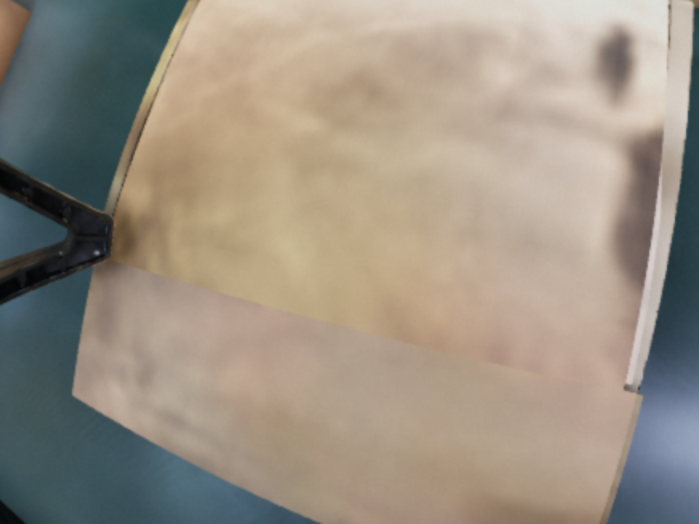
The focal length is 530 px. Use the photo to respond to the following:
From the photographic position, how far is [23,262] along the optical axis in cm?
14.1

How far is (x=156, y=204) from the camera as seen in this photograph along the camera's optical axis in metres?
0.173

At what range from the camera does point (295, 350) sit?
0.139 m

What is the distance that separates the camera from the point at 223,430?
146 millimetres

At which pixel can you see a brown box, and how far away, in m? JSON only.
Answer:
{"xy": [401, 258], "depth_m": 0.132}

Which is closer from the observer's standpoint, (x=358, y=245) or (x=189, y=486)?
(x=358, y=245)

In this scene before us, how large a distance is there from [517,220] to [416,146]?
1.36 inches

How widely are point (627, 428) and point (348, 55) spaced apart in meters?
0.130

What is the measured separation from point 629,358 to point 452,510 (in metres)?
0.055

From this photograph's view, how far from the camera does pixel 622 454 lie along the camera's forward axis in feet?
0.337

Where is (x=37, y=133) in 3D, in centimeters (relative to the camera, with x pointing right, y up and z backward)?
(-23.4, 9.5, -34.2)

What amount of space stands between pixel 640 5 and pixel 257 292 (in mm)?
137

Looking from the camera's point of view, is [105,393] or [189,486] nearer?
[105,393]

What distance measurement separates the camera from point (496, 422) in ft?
0.376

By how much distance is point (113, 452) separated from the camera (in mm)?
246

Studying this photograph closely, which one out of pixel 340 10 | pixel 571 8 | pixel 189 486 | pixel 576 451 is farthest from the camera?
pixel 189 486

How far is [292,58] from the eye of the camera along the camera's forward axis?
16.4cm

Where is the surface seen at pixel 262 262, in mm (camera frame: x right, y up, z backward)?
(-25, 0, -149)
